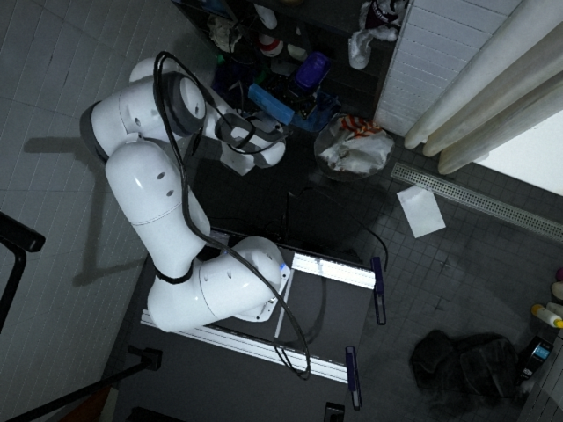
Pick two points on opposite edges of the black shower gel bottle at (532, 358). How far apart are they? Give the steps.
Real size ≈ 23.4 cm
Edges: (515, 384), (545, 340)
Apparent size = √((545 − 515)² + (384 − 340)²) = 53 px
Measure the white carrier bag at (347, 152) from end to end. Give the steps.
Real size ≈ 31.6 cm
Edges: (327, 175), (376, 123)
Apparent size = √((376 − 327)² + (175 − 123)²) = 71 px
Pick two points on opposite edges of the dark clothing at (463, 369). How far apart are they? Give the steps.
Real size ≈ 26.4 cm
Edges: (461, 391), (468, 333)
Apparent size = √((468 − 461)² + (391 − 333)²) = 58 px
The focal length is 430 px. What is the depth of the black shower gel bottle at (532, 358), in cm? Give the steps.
Depth = focal length × real size / apparent size = 430 × 23.4 / 53 = 189.8 cm
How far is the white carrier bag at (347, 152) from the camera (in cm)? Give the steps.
Depth = focal length × real size / apparent size = 430 × 31.6 / 71 = 191.4 cm
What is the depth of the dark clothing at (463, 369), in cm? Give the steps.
Depth = focal length × real size / apparent size = 430 × 26.4 / 58 = 195.7 cm
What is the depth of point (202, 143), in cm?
210.1
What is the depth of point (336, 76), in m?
1.620
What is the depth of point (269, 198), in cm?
205.9
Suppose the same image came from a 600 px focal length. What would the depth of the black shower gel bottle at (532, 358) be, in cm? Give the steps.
Depth = focal length × real size / apparent size = 600 × 23.4 / 53 = 264.9 cm
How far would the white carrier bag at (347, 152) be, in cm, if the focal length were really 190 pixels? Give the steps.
Depth = focal length × real size / apparent size = 190 × 31.6 / 71 = 84.6 cm
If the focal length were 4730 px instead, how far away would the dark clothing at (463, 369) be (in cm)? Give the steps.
Depth = focal length × real size / apparent size = 4730 × 26.4 / 58 = 2153.0 cm
